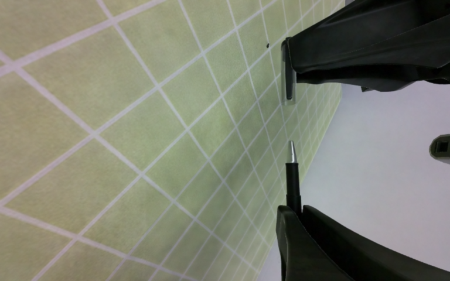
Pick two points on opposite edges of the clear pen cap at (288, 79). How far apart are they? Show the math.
True size: about 4.3 cm
Opposite edges: (288, 37), (288, 105)
Apparent size = 105 - 37 = 68 px
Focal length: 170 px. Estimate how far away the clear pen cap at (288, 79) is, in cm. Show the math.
Depth = focal length * true size / apparent size = 170 * 4.3 / 68 = 10.8 cm
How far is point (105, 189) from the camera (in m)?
0.10
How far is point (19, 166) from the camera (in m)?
0.08
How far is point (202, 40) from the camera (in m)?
0.13
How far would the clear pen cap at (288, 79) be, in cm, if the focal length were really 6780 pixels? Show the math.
Depth = focal length * true size / apparent size = 6780 * 4.3 / 68 = 428.7 cm
